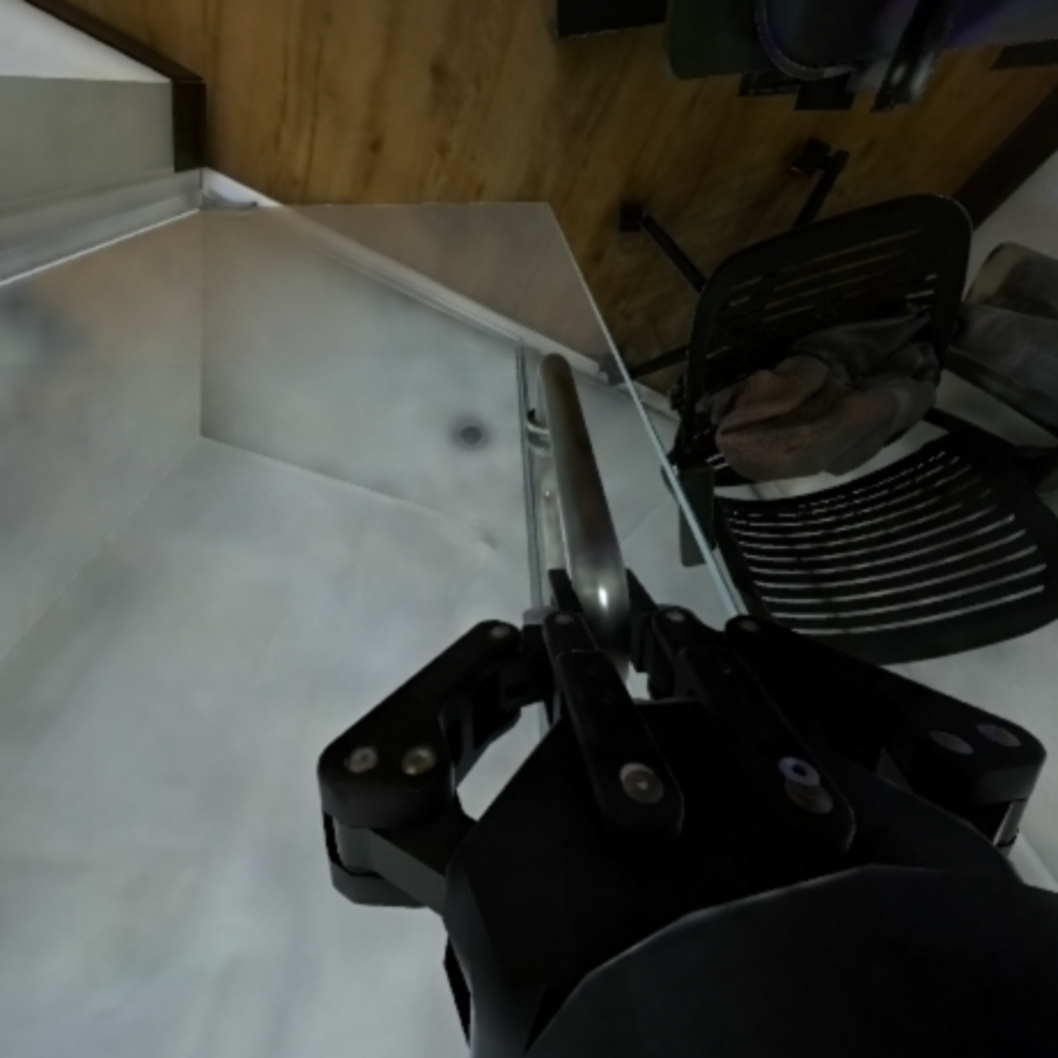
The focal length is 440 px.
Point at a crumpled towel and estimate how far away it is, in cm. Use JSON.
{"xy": [870, 340], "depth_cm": 73.8}
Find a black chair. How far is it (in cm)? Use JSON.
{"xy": [763, 349], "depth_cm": 77.9}
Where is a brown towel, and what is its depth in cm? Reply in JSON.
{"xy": [774, 418], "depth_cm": 74.0}
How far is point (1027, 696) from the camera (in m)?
0.677
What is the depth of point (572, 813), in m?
0.068
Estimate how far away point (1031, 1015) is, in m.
0.027
